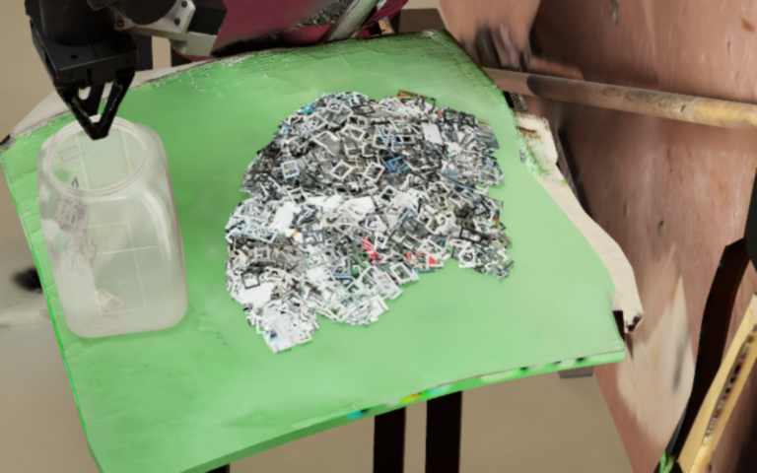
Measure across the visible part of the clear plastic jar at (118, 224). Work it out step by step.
True size ~ 11.1 cm
Endpoints: (44, 238), (177, 214)
Size in the image = sqrt((177 - 44)**2 + (238 - 214)**2) = 135 px
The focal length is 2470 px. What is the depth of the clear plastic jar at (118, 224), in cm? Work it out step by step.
Distance = focal length * true size / size in the image = 2470 * 11.1 / 135 = 203.1 cm
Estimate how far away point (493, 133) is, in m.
2.28
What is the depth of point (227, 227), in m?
2.16
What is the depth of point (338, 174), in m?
2.19
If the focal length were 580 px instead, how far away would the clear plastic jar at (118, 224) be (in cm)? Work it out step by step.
Distance = focal length * true size / size in the image = 580 * 11.1 / 135 = 47.7 cm
